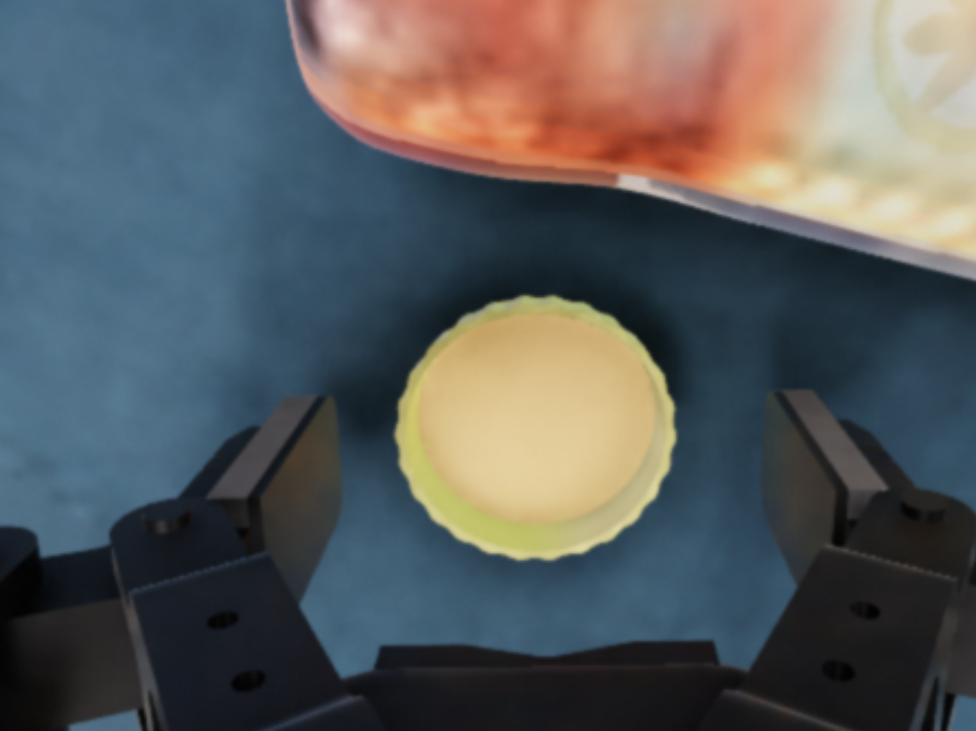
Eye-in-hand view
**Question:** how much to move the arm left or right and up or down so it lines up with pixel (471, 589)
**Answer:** Left by 1.6 centimeters, then down by 3.8 centimeters

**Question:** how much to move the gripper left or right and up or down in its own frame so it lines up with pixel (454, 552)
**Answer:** Left by 1.9 centimeters, then down by 3.0 centimeters

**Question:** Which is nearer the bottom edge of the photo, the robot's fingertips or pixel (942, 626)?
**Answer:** Pixel (942, 626)

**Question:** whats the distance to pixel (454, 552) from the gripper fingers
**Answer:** 3.9 centimeters

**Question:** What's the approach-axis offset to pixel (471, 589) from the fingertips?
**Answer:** 1.7 centimeters

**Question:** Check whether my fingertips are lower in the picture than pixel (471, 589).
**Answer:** No

